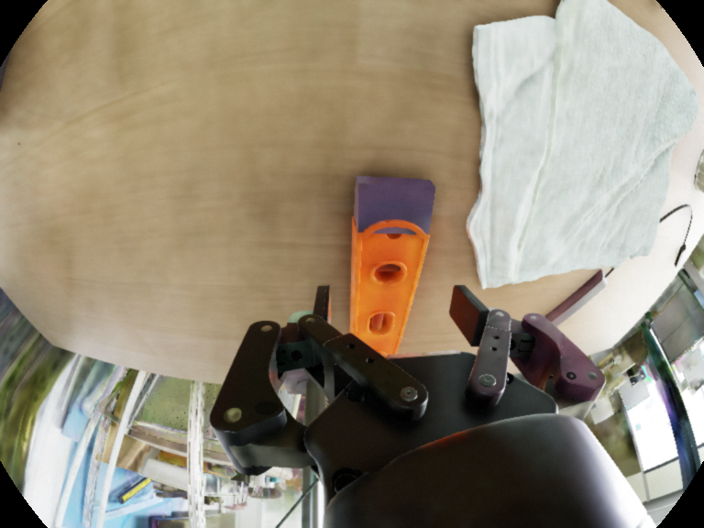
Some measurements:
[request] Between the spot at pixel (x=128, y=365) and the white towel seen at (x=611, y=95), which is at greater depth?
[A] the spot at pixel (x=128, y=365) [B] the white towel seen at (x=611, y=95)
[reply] A
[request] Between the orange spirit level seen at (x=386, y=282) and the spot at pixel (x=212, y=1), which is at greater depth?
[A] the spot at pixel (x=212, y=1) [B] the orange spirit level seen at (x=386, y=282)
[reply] B
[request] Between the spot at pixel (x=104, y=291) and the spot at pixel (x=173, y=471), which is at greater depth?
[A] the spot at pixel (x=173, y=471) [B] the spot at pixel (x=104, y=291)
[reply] A
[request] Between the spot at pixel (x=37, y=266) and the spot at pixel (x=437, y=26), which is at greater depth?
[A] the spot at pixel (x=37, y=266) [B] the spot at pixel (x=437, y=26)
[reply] A
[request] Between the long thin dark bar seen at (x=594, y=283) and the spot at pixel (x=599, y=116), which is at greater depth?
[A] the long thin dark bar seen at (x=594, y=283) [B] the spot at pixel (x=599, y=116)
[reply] A
